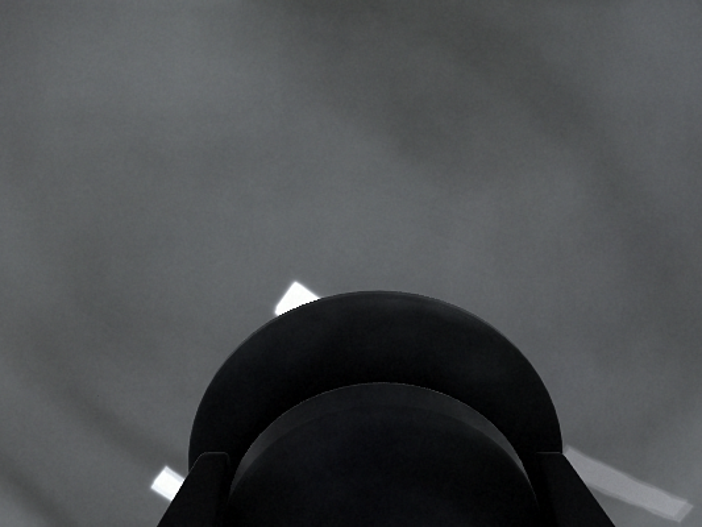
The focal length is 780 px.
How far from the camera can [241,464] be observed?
108 mm

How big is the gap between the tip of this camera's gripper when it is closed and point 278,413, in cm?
1.6

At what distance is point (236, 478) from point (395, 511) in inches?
0.89

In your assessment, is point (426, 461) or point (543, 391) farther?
point (543, 391)

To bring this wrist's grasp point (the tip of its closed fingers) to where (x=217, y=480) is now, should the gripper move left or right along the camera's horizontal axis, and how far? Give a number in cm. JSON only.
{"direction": "left", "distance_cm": 2.1}

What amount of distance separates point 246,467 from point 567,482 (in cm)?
4.4

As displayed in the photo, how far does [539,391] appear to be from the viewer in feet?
0.40

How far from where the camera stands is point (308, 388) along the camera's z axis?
11.7cm

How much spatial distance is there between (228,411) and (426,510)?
3.6 cm

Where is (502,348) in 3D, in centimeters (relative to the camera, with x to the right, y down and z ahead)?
(2.3, 1.3, 11.9)

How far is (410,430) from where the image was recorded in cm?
10.0

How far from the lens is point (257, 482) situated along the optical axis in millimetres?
102

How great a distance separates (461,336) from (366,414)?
0.95 inches

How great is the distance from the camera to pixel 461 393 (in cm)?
11.7

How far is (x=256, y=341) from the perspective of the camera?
0.387ft

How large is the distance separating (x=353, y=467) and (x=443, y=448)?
0.038ft

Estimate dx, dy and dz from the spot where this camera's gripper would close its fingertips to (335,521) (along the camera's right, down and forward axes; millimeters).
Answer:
(-4, 2, -18)

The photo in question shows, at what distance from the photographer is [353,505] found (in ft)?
0.33

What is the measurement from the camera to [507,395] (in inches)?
4.70

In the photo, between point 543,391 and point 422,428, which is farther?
point 543,391

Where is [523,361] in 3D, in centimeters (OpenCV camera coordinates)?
(2.6, 1.5, 12.0)

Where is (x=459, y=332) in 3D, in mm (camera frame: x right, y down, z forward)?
(16, 10, 117)

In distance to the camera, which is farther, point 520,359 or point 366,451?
point 520,359

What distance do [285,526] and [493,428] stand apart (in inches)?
1.21
